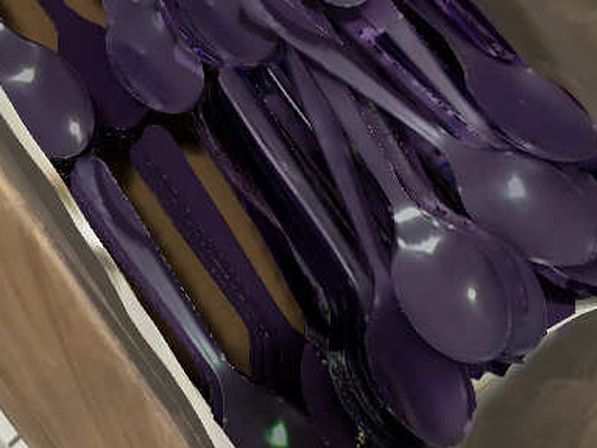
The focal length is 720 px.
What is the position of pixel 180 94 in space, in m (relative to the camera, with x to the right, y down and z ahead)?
(-0.046, -0.051, 0.278)

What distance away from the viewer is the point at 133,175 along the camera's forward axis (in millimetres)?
324

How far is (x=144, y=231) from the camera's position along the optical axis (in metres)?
0.251

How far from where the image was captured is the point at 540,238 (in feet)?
0.850

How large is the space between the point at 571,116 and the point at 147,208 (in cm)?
17.6

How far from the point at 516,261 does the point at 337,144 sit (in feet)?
0.233

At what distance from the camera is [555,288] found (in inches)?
11.35

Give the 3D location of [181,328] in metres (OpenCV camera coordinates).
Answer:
(-0.041, 0.037, 0.250)

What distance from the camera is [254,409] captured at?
0.250 metres

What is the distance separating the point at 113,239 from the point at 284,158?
0.231 ft

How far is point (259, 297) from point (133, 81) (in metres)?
0.098

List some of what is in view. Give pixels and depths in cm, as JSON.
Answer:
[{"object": "bare spoon", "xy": [555, 231], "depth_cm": 25.9}]

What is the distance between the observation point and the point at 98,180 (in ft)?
0.825

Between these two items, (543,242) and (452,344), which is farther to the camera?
(543,242)

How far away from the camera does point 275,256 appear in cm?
26.7

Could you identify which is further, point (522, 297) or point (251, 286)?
point (251, 286)

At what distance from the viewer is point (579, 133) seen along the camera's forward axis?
266mm
